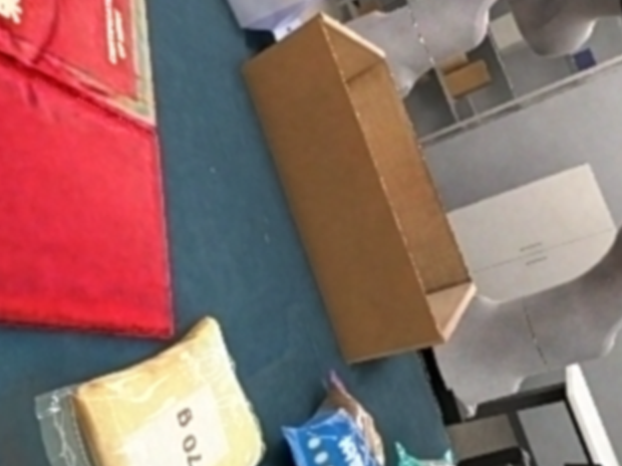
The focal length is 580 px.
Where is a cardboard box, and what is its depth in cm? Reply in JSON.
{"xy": [377, 239], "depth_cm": 59.8}
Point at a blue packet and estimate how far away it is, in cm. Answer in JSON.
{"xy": [337, 465], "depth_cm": 44.0}
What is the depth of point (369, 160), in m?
0.60
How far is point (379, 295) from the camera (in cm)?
60.0
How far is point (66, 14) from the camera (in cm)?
41.3
